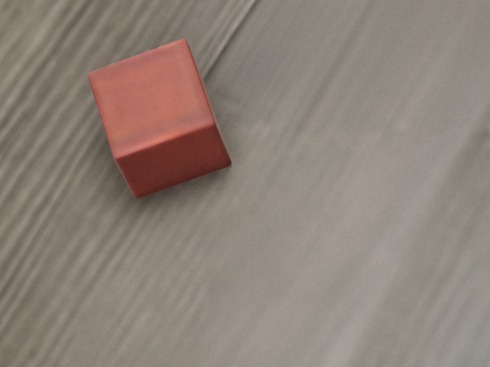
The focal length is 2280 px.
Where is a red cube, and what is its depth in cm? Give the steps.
Position in the image: (152, 121)
Endpoints: (135, 55), (181, 183)
Size in pixels = √((181 - 135)² + (183 - 55)²) = 136 px
Real size ≈ 4.0 cm
Depth = focal length × real size / size in pixels = 2280 × 4.0 / 136 = 67.1 cm
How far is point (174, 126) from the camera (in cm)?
62.7
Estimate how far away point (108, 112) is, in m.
0.632
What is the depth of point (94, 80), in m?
0.637
